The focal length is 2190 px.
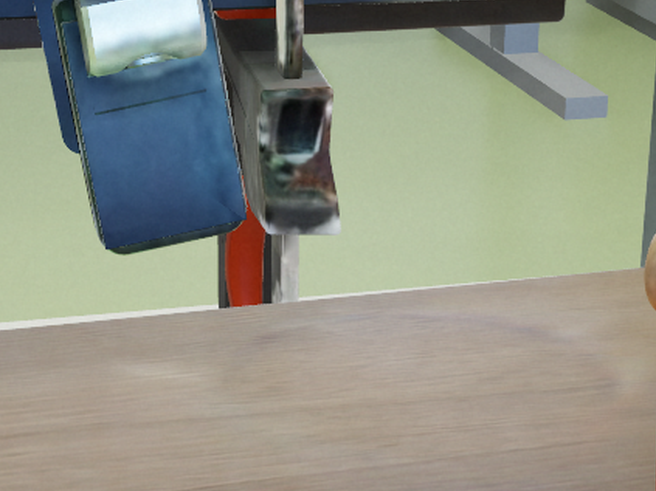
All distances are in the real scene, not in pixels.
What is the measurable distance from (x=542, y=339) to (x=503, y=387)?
36 mm

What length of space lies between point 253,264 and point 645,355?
0.197 m

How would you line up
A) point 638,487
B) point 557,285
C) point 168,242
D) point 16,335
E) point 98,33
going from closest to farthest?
point 98,33, point 168,242, point 638,487, point 16,335, point 557,285

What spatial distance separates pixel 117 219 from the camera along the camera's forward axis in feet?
1.011

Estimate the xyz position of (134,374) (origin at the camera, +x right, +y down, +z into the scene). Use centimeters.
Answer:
(-4.7, 3.1, 53.2)

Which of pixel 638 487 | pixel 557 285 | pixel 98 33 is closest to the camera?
pixel 98 33

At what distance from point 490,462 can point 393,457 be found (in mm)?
22

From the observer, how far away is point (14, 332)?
0.557 meters

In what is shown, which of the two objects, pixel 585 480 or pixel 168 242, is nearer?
pixel 168 242

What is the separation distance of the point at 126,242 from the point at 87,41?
33 millimetres

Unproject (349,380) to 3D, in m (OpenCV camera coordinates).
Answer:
(0.005, 0.033, 0.531)

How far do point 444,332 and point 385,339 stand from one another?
0.017m

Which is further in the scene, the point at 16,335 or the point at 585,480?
the point at 16,335

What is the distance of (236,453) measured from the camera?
1.601 feet

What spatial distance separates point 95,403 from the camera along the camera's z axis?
514 mm

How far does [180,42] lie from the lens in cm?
29.3

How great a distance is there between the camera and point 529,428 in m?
0.505

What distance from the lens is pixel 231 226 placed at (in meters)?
0.312

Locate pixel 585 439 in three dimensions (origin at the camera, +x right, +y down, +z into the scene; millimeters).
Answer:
(59, 44, 499)

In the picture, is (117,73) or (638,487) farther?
(638,487)

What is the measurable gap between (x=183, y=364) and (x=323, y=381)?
0.117 feet

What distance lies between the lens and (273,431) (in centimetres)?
50.0

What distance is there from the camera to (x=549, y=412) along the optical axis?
1.686 ft
